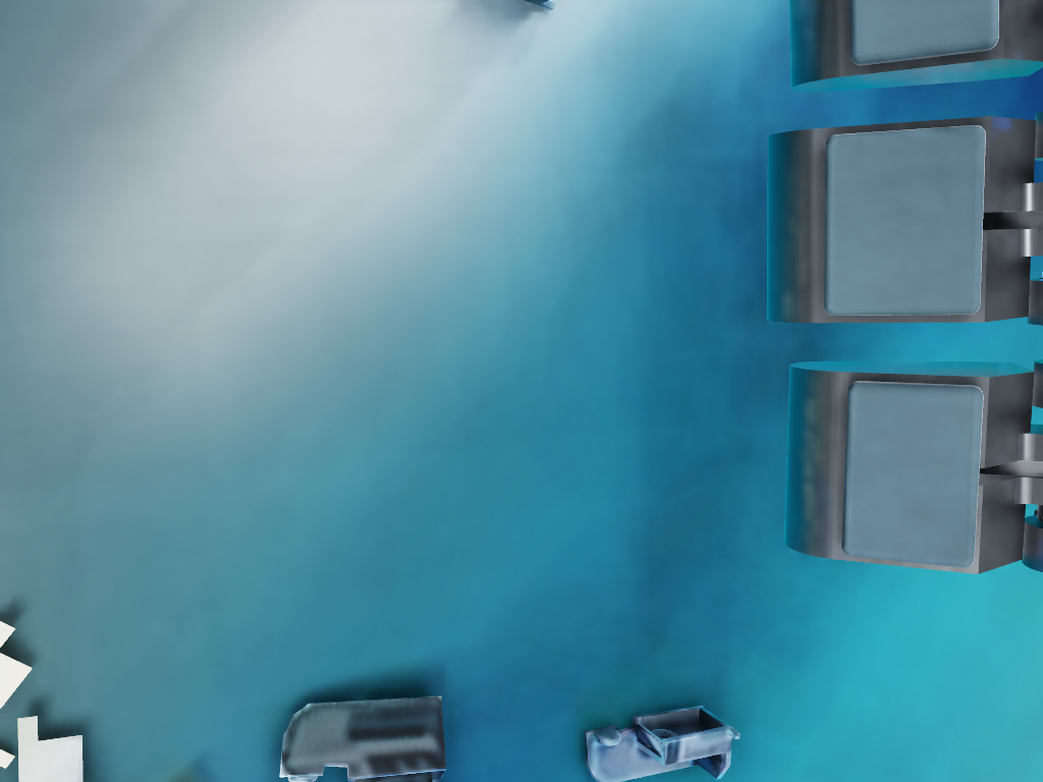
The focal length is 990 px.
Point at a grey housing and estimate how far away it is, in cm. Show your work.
Location: (314, 742)
Opposite edges: (282, 739), (443, 739)
Size in the image = 443 − 282 = 161 px
Physical size ≈ 2.2 cm
Depth = focal length × physical size / size in the image = 990 × 2.2 / 161 = 13.5 cm
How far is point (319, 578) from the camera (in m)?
0.140
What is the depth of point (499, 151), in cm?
14.3
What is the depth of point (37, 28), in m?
0.118
